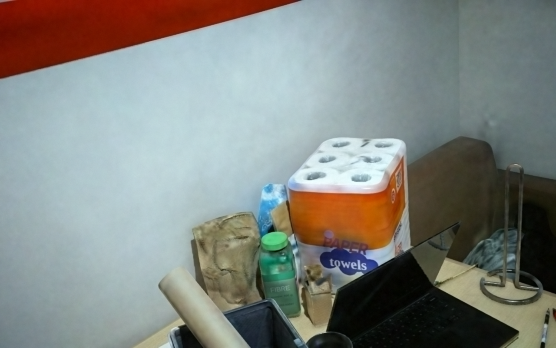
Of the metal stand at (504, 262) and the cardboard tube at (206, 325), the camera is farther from the metal stand.
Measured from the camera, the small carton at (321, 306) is 120 cm away.
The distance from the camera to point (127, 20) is 109 cm.
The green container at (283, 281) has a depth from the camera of 122 cm.
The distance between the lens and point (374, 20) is 162 cm.
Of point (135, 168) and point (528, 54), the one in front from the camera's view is point (135, 168).
